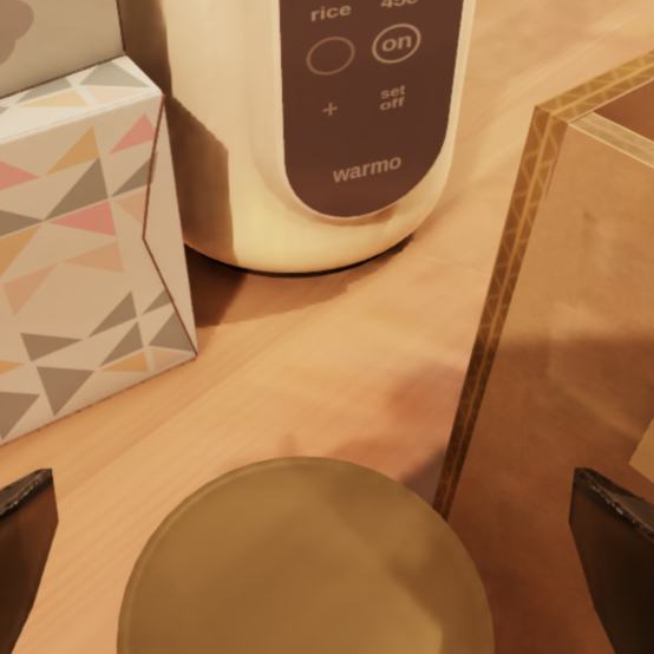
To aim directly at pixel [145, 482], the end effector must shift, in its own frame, down.
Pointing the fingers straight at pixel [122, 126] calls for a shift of 58mm to the left and 50mm up.
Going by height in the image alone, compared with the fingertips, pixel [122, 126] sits higher.
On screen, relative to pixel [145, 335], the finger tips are lower.
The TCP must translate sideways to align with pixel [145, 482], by 59mm to the left.
